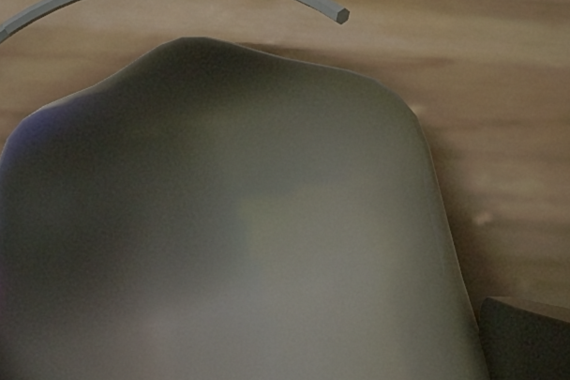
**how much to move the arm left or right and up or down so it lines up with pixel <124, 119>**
Left 1.2 centimetres, then up 3.1 centimetres.

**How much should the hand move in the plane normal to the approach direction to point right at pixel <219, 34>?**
Right 0.4 centimetres, then up 4.6 centimetres.

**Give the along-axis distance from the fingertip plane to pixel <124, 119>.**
~1.9 centimetres.

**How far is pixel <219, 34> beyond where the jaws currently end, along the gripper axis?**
~6.2 centimetres.

